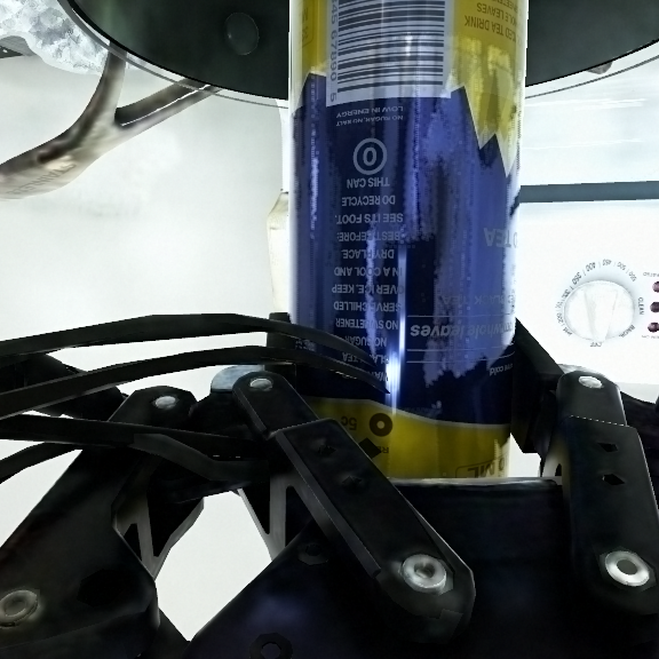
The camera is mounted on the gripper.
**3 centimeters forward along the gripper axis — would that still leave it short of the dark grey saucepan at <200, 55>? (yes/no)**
yes

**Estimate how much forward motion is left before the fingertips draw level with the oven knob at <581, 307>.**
About 29.5 centimeters, forward only.

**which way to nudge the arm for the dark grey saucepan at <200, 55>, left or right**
Left!

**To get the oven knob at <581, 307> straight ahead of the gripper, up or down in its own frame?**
To aim directly at the oven knob at <581, 307>, the end effector must shift, in its own frame, down.

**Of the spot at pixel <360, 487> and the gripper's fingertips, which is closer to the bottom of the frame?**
The spot at pixel <360, 487> is closer to the bottom edge than the gripper's fingertips.

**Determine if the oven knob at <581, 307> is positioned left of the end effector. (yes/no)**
no

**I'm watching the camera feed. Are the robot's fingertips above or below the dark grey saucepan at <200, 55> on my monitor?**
In the picture, the robot's fingertips are below the dark grey saucepan at <200, 55>.

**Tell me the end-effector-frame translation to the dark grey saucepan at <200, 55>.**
Move the gripper 5.6 centimeters left, 7.4 centimeters up and 7.0 centimeters forward.

